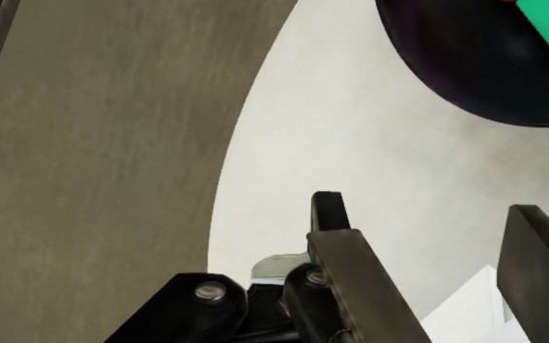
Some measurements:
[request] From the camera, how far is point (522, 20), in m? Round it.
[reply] 0.39
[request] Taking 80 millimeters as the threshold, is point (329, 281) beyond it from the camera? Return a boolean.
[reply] true
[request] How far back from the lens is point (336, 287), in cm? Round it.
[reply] 10
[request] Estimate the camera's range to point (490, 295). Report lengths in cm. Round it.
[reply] 41
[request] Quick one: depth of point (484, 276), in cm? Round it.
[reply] 42
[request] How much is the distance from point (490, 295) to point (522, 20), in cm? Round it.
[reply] 15
